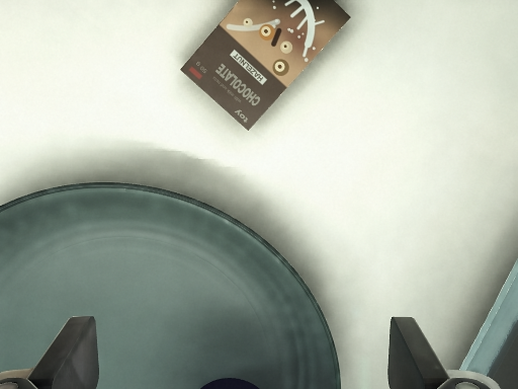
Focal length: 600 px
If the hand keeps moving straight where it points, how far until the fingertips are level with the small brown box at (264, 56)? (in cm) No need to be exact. Roughly 14 centimeters.
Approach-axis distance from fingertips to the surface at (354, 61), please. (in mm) Roughly 161 millimeters.
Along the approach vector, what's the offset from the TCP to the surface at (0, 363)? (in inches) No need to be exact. Roughly 6 inches.
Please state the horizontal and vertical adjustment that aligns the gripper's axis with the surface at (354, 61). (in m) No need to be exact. Right by 0.06 meters, up by 0.08 meters.
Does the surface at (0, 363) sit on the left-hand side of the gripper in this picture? Yes.
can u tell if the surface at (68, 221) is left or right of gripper Left.
